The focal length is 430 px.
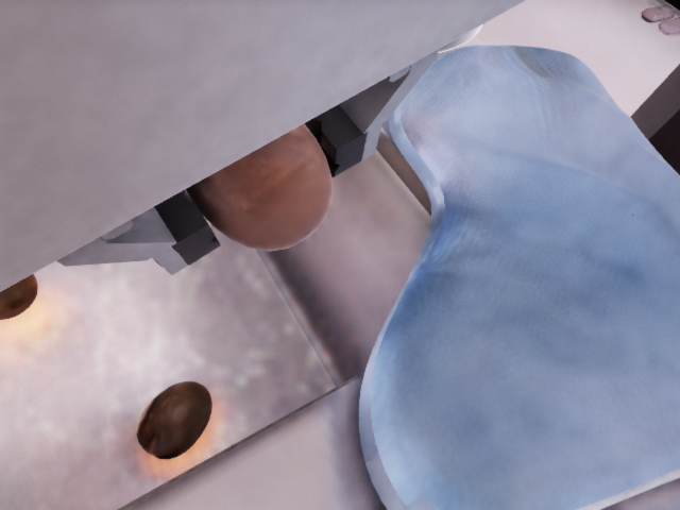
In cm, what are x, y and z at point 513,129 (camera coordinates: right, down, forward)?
(7.9, -5.7, 19.8)

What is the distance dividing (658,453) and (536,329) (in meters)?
0.046

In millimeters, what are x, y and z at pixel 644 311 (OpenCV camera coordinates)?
(103, 19, 147)

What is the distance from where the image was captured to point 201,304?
1.188ft

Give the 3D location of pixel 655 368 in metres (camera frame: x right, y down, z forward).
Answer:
(0.098, 0.035, 0.135)

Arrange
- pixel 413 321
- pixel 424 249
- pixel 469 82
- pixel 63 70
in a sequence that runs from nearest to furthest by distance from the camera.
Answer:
1. pixel 63 70
2. pixel 413 321
3. pixel 424 249
4. pixel 469 82

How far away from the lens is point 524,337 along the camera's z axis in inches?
5.24

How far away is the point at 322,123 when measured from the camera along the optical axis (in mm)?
110

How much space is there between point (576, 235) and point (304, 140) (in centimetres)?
11.4

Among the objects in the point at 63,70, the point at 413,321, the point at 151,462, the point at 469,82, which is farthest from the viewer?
the point at 151,462

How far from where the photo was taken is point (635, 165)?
19.8 centimetres

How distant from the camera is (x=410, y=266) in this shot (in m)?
0.219

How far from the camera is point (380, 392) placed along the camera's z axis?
11.9 cm

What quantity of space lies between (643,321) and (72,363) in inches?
13.68

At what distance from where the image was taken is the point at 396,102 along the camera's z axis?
4.14 inches

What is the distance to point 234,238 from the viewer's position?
0.110m

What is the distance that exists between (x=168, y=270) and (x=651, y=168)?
0.209 m

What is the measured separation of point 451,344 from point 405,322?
0.015 metres

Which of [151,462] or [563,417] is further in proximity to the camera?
[151,462]

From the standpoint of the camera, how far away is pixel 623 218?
169 millimetres

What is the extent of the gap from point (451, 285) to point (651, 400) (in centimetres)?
6.7

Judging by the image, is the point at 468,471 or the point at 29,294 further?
the point at 29,294

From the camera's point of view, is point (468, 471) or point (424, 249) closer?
point (468, 471)
